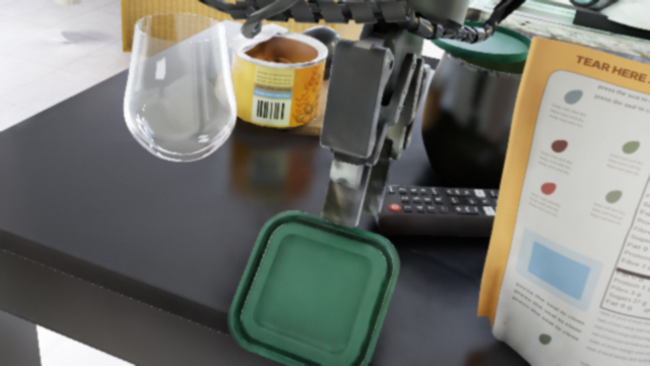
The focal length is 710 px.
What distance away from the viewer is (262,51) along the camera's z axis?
2.243ft

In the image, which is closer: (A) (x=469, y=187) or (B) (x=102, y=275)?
(B) (x=102, y=275)

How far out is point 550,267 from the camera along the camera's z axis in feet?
1.290

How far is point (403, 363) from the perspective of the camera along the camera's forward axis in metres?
0.414

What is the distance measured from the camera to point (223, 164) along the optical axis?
59.4cm

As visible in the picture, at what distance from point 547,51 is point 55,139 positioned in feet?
1.366

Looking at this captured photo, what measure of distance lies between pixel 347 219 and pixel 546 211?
0.359 ft

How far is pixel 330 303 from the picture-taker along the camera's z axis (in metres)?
0.420

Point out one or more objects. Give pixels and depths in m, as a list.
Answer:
- green lid (300,311): 0.422 m
- clear container (179,96): 0.538 m

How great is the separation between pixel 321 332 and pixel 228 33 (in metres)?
0.548

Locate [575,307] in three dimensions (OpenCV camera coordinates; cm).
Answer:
(13.7, 6.8, 39.0)

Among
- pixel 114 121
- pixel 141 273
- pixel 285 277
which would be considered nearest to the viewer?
pixel 285 277

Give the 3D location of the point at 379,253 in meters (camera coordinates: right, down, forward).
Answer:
(0.032, 0.042, 0.420)

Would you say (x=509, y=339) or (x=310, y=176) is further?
(x=310, y=176)

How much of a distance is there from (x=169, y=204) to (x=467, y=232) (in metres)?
0.223

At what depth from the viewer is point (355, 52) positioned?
0.358 m

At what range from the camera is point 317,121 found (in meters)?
0.662

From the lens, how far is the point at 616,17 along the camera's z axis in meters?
0.947
